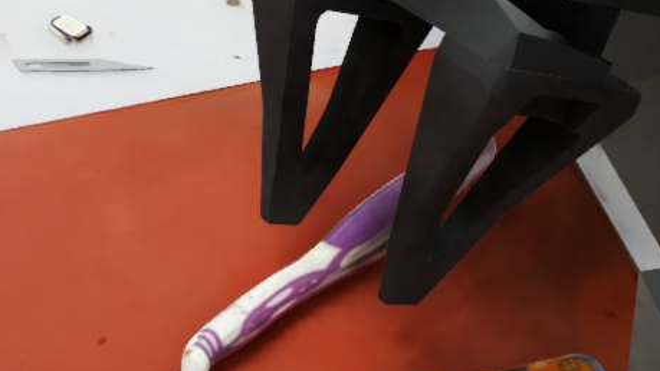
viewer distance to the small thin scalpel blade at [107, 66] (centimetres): 76.3
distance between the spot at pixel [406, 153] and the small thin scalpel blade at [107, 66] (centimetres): 9.7
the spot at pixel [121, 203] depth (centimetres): 71.4
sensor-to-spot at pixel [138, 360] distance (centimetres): 66.7
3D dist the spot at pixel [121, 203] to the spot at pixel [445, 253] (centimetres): 10.5
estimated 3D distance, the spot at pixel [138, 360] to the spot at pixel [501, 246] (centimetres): 10.5
